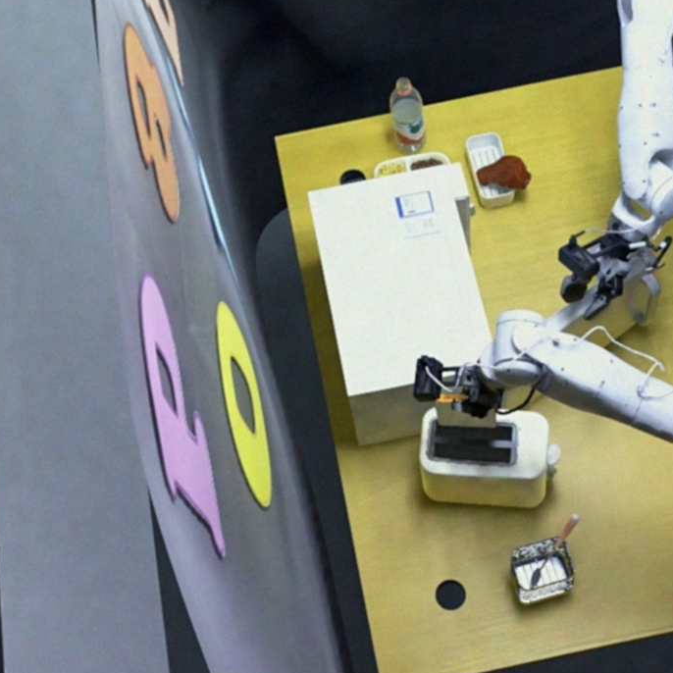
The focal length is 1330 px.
> Please verify whether the lens is less than 6.5 m from the white rectangular dish at x=478, y=144. Return a boolean.
True
> camera to the spot at pixel x=459, y=311 distance pls
Use metres. Just the number.
2.34
> Is the clear water bottle at x=404, y=121 nearer the camera than the spot at pixel x=666, y=86 is? Return a boolean.
False
> distance camera the spot at pixel x=491, y=357
Use metres. Just the number.
2.07
